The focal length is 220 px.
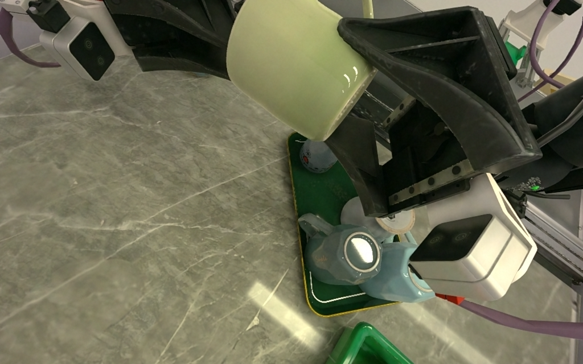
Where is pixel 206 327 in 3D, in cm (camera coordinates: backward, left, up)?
(-29.7, 11.7, -20.1)

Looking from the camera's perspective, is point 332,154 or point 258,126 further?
point 258,126

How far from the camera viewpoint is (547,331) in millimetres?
127

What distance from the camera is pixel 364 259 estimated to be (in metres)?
0.26

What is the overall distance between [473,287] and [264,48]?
7.10 inches

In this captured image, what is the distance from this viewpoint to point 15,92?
357 millimetres

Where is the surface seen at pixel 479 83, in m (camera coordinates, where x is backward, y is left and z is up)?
(-0.119, -0.104, 0.055)

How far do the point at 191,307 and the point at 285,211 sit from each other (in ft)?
0.64

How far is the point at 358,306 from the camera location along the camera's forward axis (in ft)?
1.08

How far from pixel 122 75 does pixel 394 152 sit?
0.50 meters

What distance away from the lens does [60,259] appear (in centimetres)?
29.1

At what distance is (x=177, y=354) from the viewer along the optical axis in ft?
0.92

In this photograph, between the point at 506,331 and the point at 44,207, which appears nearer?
the point at 44,207

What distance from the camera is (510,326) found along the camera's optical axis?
136 mm

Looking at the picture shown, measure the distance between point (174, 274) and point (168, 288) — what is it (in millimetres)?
19

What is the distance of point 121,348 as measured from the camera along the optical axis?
0.890 ft

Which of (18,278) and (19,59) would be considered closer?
(18,278)
